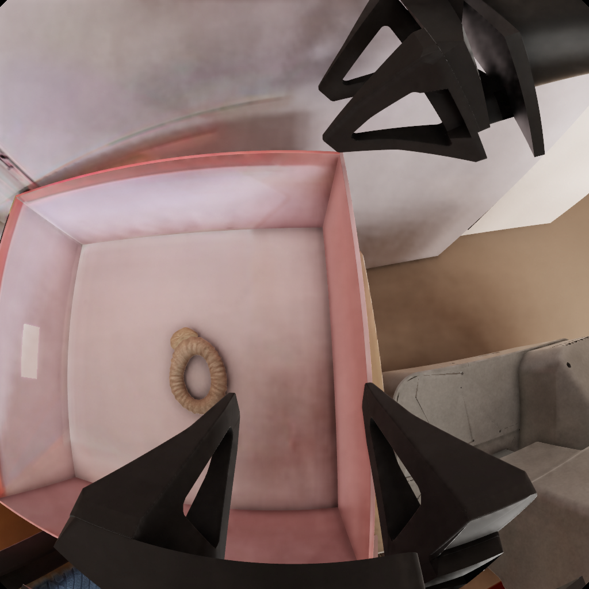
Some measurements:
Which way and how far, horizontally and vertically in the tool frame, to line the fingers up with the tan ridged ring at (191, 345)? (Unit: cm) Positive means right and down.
(-9.6, 5.2)
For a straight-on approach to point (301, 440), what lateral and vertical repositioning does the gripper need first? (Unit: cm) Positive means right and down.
(0.3, 13.1)
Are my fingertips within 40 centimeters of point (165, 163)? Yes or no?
Yes
